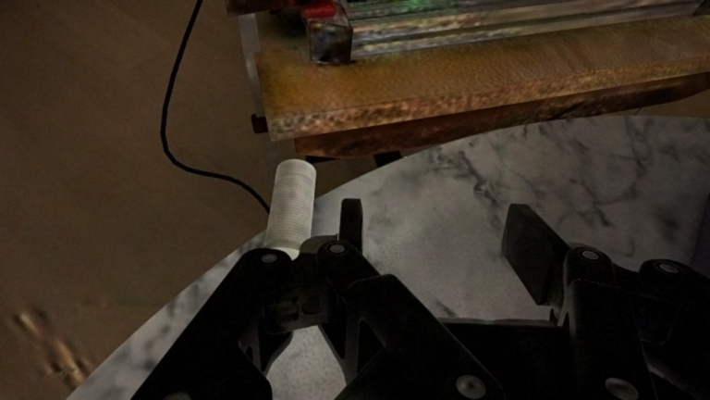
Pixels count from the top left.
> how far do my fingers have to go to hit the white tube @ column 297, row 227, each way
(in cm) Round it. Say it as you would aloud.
left by seven centimetres; down by five centimetres; forward by eight centimetres
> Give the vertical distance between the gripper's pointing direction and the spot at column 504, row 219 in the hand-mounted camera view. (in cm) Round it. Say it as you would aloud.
down by six centimetres
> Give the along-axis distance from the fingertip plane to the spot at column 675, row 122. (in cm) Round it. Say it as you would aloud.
twenty-one centimetres
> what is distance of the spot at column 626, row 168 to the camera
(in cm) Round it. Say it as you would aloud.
thirty-four centimetres
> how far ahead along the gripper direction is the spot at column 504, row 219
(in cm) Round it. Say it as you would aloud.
twelve centimetres
